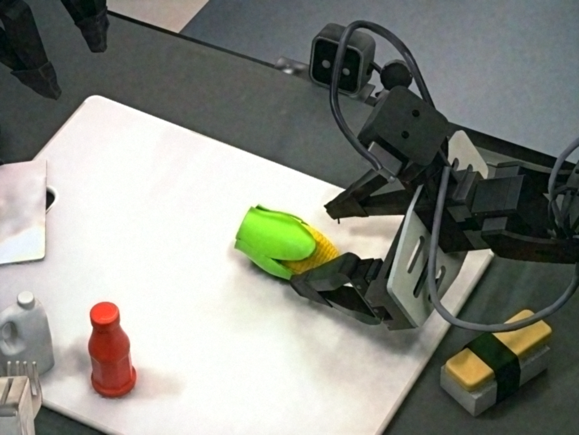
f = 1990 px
- In this picture, how far from the camera is the green husk leaf near (272, 243)? Use m. A rough figure will do.
- 1.4 meters
- For this image, determine the depth of the red bottle near (109, 361). Use m. A rough figure will do.
- 1.3 meters
- Looking at this photo, what's the depth of the omelette sushi near (508, 359)? Use m. A rough figure will do.
- 1.4 meters
- i need the depth for the surface at (51, 365)
Use m. A rough figure will do.
- 1.4 meters
- How far away from the viewer does the surface at (577, 253) sit? Use m. A rough figure will do.
- 1.3 meters
